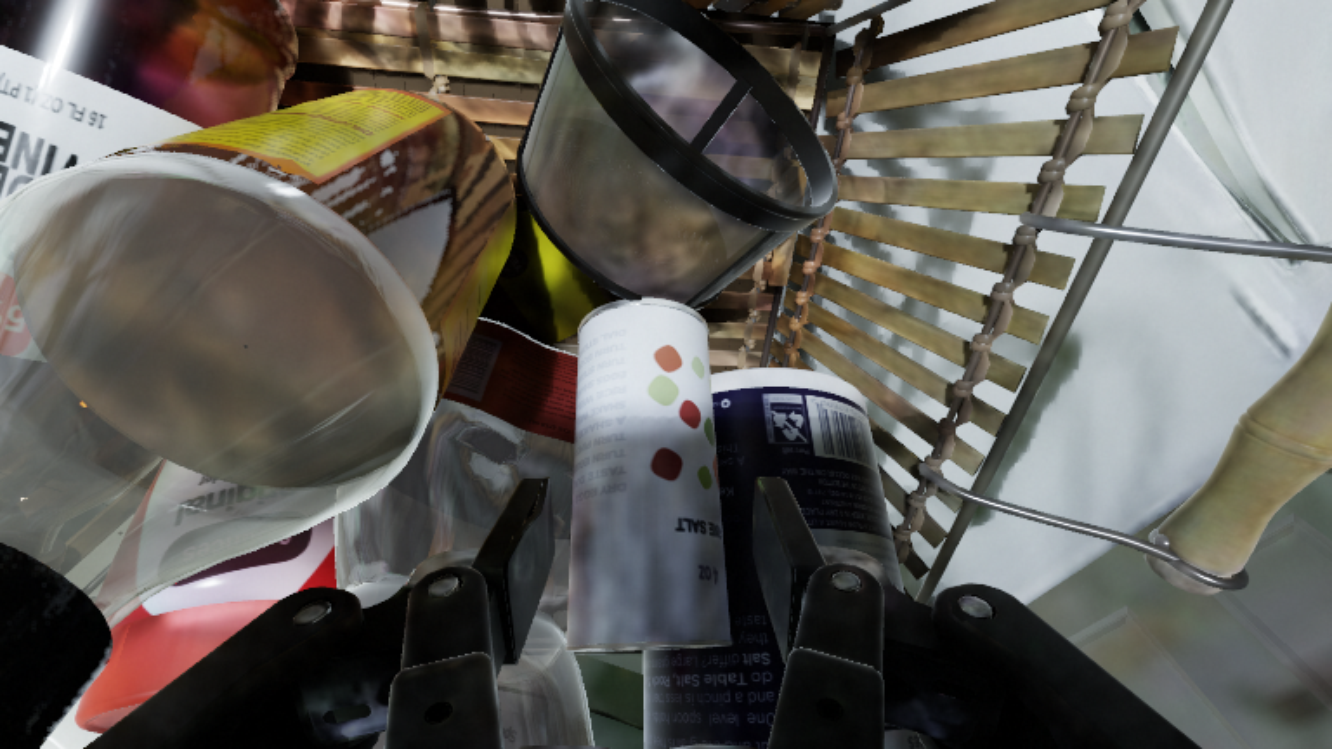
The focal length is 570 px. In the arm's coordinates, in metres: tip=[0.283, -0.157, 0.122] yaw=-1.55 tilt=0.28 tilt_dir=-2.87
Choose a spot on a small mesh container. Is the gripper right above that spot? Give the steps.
Small mesh container: at (651, 167)
Where the gripper would land: (644, 370)
Gap right in the image ≈ 0.003 m
Gap up in the image ≈ 0.074 m
Image right, in the arm's axes = (cos(yaw), sin(yaw)) = (cos(-1.55), sin(-1.55)) = (0.021, -1.000)
Image up, in the arm's axes = (-sin(yaw), cos(yaw)) = (1.000, 0.021)
Move = gap right × image right + gap up × image up = 0.003 × (0.021, -1.000) + 0.074 × (1.000, 0.021) = (0.074, -0.001) m
Target = tip + move = (0.283, -0.157) + (0.074, -0.001) = (0.357, -0.158) m
Distance to move = √(0.074² + (-0.001)²) = 0.074 m
Lined up (within 0.02 m)? 0.074 ≥ 0.02, so no
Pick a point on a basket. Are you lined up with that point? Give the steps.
Basket: at (1266, 465)
Where the gripper would land: (644, 370)
Gap right in the image ≈ 0.161 m
Gap up in the image ≈ 0.002 m
Image right, in the arm's axes = (cos(yaw), sin(yaw)) = (cos(-1.55), sin(-1.55)) = (0.021, -1.000)
Image up, in the arm's axes = (-sin(yaw), cos(yaw)) = (1.000, 0.021)
Move = gap right × image right + gap up × image up = 0.161 × (0.021, -1.000) + 0.002 × (1.000, 0.021) = (0.005, -0.161) m
Target = tip + move = (0.283, -0.157) + (0.005, -0.161) = (0.288, -0.318) m
Distance to move = √(0.005² + (-0.161)²) = 0.161 m
Lined up (within 0.02 m)? 0.161 ≥ 0.02, so no
